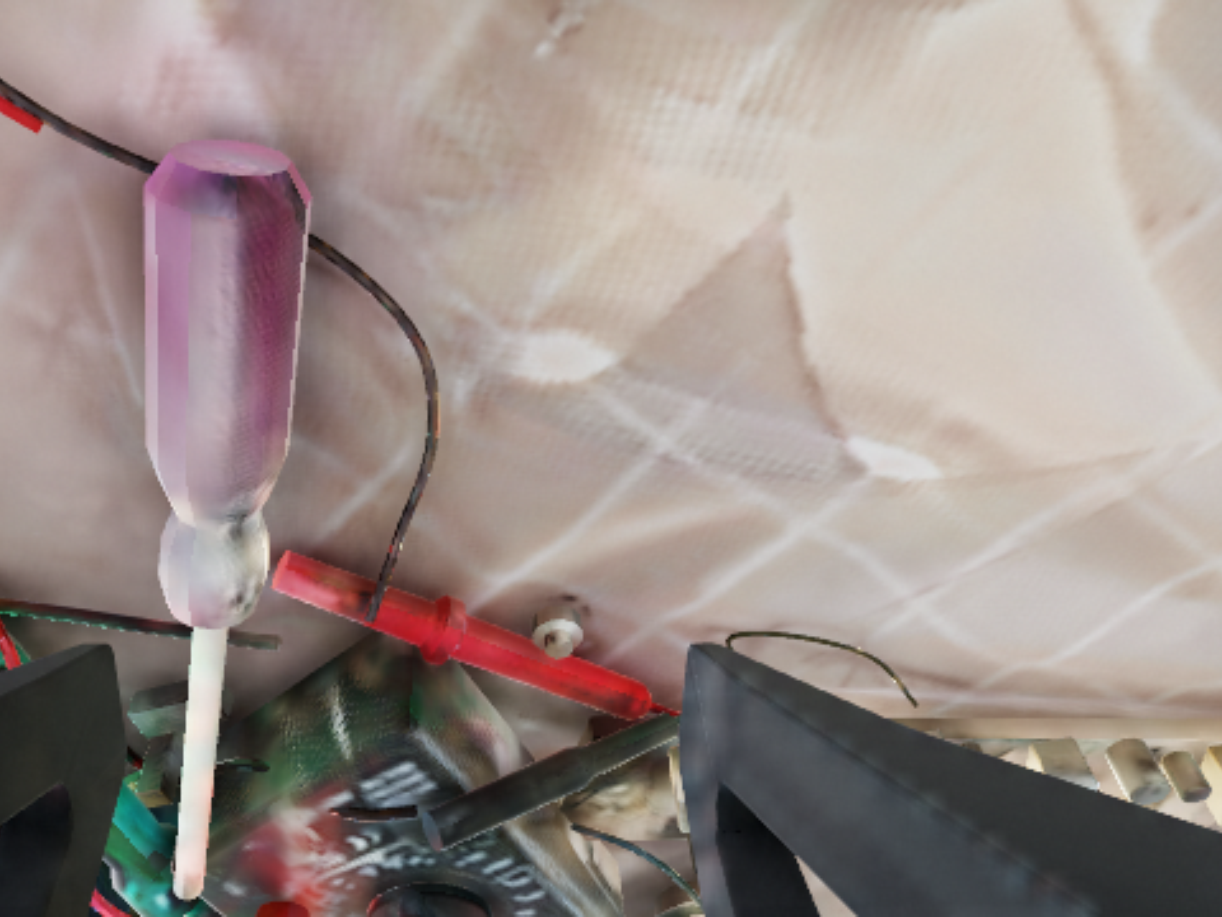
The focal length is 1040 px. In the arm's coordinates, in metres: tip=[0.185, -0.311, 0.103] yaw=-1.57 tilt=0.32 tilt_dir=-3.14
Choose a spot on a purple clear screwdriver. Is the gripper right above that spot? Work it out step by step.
Purple clear screwdriver: at (197, 406)
Spot straight below the gripper: (423, 272)
Offset right in the picture ≈ -0.033 m
Offset up in the picture ≈ -0.008 m
Picture right, in the arm's axes = (cos(yaw), sin(yaw)) = (cos(-1.57), sin(-1.57)) = (0.001, -1.000)
Picture up, in the arm's axes = (-sin(yaw), cos(yaw)) = (1.000, 0.001)
Move = offset right × picture right + offset up × picture up = -0.033 × (0.001, -1.000) + (-0.008) × (1.000, 0.001) = (-0.008, 0.033) m
New position = tip + move = (0.185, -0.311) + (-0.008, 0.033) = (0.177, -0.278) m
Distance to move = √((-0.008)² + 0.033²) = 0.034 m
Lined up (within 0.02 m)? 0.034 ≥ 0.02, so no
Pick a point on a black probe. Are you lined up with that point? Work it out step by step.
Black probe: at (625, 745)
Spot straight below the gripper: (423, 272)
Offset right in the picture ≈ 0.042 m
Offset up in the picture ≈ -0.106 m
Picture right, in the arm's axes = (cos(yaw), sin(yaw)) = (cos(-1.57), sin(-1.57)) = (0.001, -1.000)
Picture up, in the arm's axes = (-sin(yaw), cos(yaw)) = (1.000, 0.001)
Move = offset right × picture right + offset up × picture up = 0.042 × (0.001, -1.000) + (-0.106) × (1.000, 0.001) = (-0.106, -0.042) m
New position = tip + move = (0.185, -0.311) + (-0.106, -0.042) = (0.079, -0.353) m
Distance to move = √((-0.106)² + (-0.042)²) = 0.114 m
Lined up (within 0.02 m)? 0.114 ≥ 0.02, so no
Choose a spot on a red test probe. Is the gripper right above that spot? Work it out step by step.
Red test probe: at (579, 683)
Spot straight below the gripper: (423, 272)
Offset right in the picture ≈ 0.032 m
Offset up in the picture ≈ -0.096 m
Picture right, in the arm's axes = (cos(yaw), sin(yaw)) = (cos(-1.57), sin(-1.57)) = (0.001, -1.000)
Picture up, in the arm's axes = (-sin(yaw), cos(yaw)) = (1.000, 0.001)
Move = offset right × picture right + offset up × picture up = 0.032 × (0.001, -1.000) + (-0.096) × (1.000, 0.001) = (-0.096, -0.032) m
New position = tip + move = (0.185, -0.311) + (-0.096, -0.032) = (0.089, -0.343) m
Distance to move = √((-0.096)² + (-0.032)²) = 0.101 m
Lined up (within 0.02 m)? 0.101 ≥ 0.02, so no
